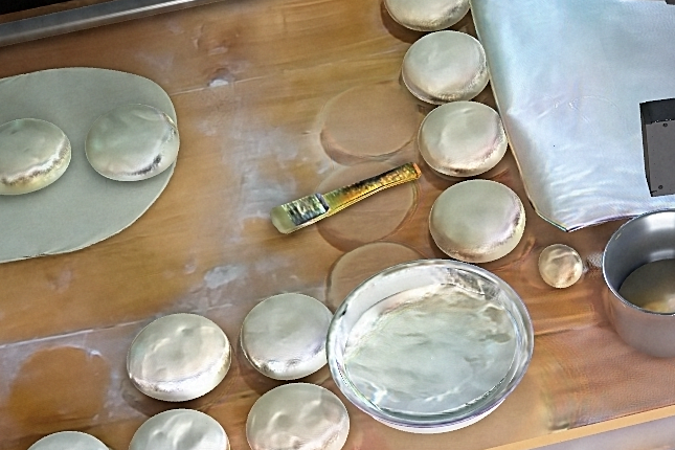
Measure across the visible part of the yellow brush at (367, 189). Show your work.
Physical span ≈ 16.9 cm
Opposite edges: (273, 223), (420, 171)
Span in the image = sqrt((420 - 273)^2 + (223 - 171)^2) = 156 px
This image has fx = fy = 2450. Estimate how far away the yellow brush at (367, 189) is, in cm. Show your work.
Depth = focal length * physical span / span in the image = 2450 * 16.9 / 156 = 265.4 cm
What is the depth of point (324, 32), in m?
2.793
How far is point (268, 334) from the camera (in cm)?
248.6
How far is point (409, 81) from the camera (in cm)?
270.6
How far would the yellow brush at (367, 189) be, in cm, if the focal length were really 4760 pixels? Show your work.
Depth = focal length * physical span / span in the image = 4760 * 16.9 / 156 = 515.7 cm
